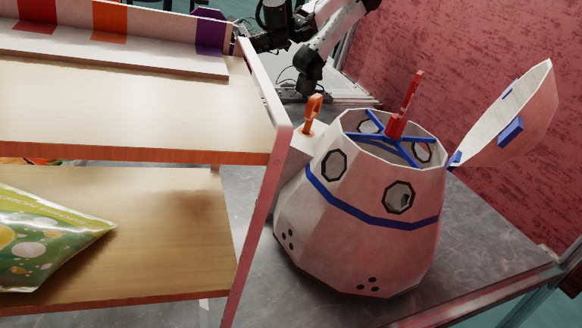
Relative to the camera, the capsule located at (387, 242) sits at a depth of 22.0 inches.
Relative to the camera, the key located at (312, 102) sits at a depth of 24.7 inches.
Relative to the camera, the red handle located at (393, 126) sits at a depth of 23.0 inches.
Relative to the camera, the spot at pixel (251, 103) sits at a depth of 14.1 inches.
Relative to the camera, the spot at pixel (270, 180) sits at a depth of 12.2 inches.
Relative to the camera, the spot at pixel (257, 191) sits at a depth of 31.1 inches.
